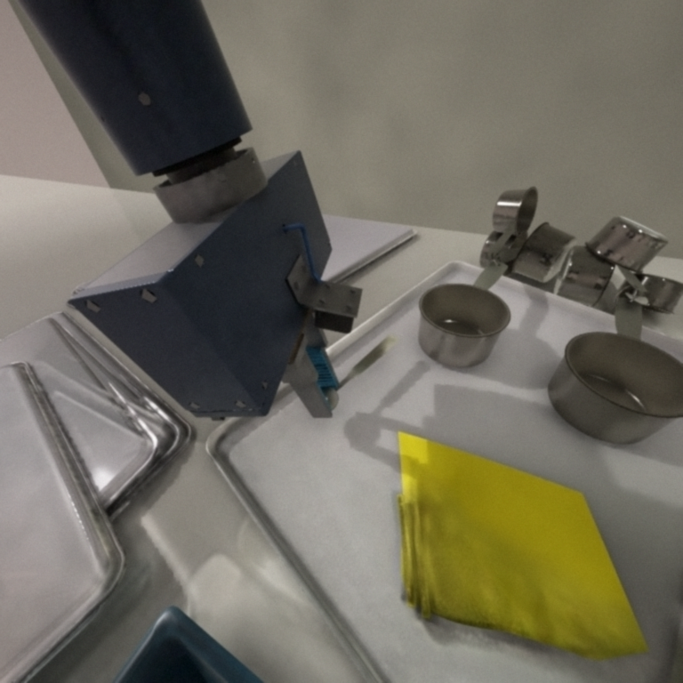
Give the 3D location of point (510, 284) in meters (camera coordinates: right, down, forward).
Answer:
(0.228, -0.078, 0.407)

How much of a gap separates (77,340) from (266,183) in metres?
0.375

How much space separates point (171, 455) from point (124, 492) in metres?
0.039

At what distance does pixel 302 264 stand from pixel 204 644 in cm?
18.4

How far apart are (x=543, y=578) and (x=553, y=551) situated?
0.018 metres

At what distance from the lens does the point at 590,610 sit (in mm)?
177

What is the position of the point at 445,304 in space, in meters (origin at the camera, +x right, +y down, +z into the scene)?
(0.122, -0.043, 0.354)

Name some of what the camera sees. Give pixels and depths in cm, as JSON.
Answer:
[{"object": "yellow cloth", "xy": [479, 574], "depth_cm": 18.8}, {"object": "measuring spoon", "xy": [362, 367], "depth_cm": 28.7}]

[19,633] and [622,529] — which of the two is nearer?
[19,633]

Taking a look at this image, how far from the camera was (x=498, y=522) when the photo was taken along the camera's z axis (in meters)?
0.207

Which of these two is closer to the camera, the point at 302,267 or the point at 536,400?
the point at 302,267

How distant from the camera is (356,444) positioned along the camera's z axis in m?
0.263

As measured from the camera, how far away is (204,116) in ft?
0.371

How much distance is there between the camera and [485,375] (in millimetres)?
310

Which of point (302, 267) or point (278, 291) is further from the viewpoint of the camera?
point (302, 267)

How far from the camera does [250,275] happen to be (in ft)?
0.440

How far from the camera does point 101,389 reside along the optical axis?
0.301 meters

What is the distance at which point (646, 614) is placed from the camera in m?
0.177
